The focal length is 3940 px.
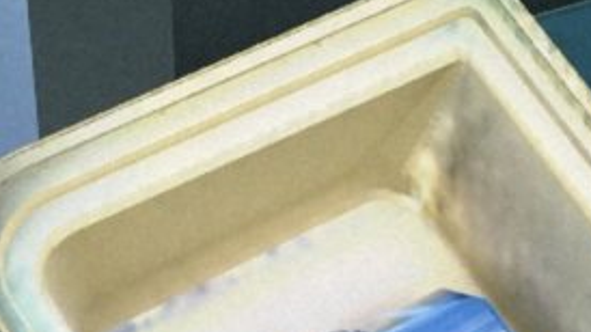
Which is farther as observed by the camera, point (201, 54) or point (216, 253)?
point (201, 54)

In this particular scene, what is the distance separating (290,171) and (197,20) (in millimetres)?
192

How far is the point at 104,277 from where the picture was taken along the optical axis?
801 millimetres

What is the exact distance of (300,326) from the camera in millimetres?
813

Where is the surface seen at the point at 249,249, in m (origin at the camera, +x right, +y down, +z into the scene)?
(-0.010, 0.017, 0.822)

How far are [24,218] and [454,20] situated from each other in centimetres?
10.1

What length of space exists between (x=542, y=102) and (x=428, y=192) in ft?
0.13

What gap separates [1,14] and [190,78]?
2.144 feet

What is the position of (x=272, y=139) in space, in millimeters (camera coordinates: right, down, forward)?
(-5, -5, 791)

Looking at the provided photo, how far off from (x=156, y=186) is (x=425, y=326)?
0.198 ft

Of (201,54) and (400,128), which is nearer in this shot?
(400,128)

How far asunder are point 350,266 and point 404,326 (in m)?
0.04

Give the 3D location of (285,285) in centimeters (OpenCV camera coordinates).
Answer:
(-0.2, 2.5, 81.9)

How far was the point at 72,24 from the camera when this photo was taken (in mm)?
1128

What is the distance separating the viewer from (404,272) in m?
0.82

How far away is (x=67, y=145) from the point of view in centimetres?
77.9

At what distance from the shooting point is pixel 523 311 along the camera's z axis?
0.81 meters

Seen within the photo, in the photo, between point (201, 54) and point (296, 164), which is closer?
point (296, 164)

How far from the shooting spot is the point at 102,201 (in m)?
0.78

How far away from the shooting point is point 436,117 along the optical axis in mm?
816

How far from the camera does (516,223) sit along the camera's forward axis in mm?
802
